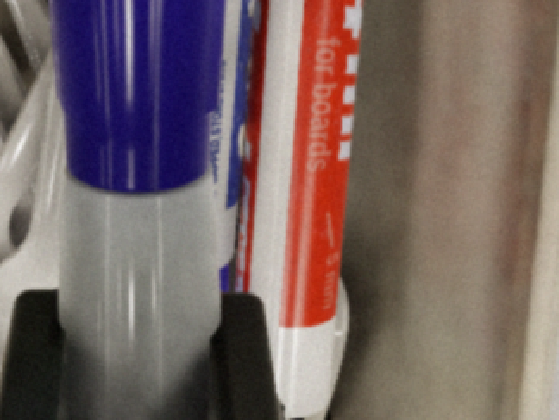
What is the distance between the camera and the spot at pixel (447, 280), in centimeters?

25.2 cm

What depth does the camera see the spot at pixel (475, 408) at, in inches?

9.9 in

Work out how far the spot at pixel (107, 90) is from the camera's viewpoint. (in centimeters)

13.6 cm

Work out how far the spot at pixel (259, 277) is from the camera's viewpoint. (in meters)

0.240 m

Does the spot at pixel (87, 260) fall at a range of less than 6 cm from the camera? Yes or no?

no

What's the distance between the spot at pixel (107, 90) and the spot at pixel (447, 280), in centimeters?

12.7 cm

